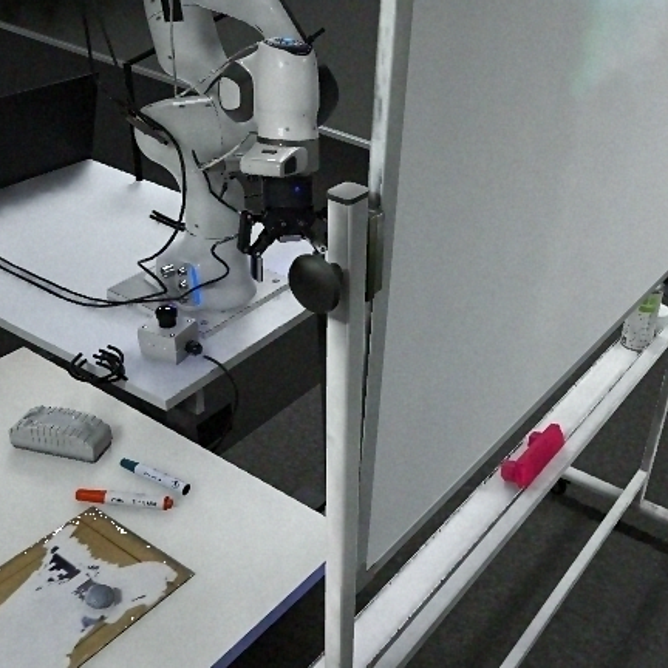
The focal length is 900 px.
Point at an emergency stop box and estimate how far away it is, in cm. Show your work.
Location: (161, 334)
Edges: (137, 340), (199, 329)
Span in the image = √((199 - 137)² + (340 - 329)²) = 63 px
Real span ≈ 10.5 cm
Depth = focal length · real span / span in the image = 900 · 10.5 / 63 = 150.0 cm
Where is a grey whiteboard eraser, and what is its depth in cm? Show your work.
Location: (90, 438)
Edges: (15, 422), (111, 442)
Span in the image = √((111 - 15)² + (442 - 422)²) = 98 px
Real span ≈ 14.2 cm
Depth = focal length · real span / span in the image = 900 · 14.2 / 98 = 130.4 cm
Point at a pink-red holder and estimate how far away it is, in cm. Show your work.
Location: (529, 463)
Edges: (509, 482), (558, 425)
Span in the image = √((558 - 509)² + (482 - 425)²) = 75 px
Real span ≈ 13.6 cm
Depth = focal length · real span / span in the image = 900 · 13.6 / 75 = 163.2 cm
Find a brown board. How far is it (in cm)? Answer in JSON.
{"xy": [44, 593], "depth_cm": 117.0}
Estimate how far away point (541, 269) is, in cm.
115.9
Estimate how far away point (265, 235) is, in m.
1.329
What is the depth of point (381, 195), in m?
0.764
